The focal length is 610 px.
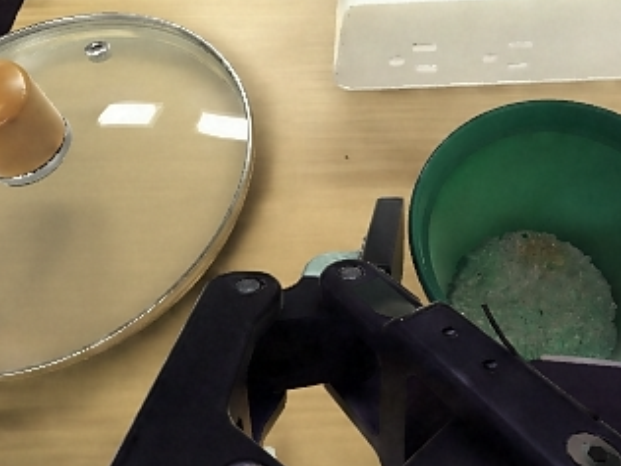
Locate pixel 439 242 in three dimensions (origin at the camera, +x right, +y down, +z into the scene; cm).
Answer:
(3.9, 0.3, 17.6)

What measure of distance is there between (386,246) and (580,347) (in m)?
0.099

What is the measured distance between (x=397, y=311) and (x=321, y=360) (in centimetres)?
2.4

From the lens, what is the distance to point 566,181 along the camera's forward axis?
0.581 feet

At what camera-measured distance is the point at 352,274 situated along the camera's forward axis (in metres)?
0.118

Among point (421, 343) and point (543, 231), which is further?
point (543, 231)

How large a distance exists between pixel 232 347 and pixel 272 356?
0.018 metres

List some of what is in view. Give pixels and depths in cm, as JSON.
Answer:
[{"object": "glass pot lid", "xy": [18, 209], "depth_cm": 24.4}, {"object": "dark green cup", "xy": [620, 162], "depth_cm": 15.6}]

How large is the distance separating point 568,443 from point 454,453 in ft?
0.051

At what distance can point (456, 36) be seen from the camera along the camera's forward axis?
0.228 meters

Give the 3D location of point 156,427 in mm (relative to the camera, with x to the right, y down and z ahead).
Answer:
(-19, 25, 87)

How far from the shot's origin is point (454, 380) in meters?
0.085

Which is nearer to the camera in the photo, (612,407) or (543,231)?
(612,407)

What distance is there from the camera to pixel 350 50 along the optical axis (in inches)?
9.52

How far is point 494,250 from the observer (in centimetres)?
20.8

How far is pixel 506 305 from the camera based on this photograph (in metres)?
0.201

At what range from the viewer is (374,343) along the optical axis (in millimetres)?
103

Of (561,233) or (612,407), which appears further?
(561,233)
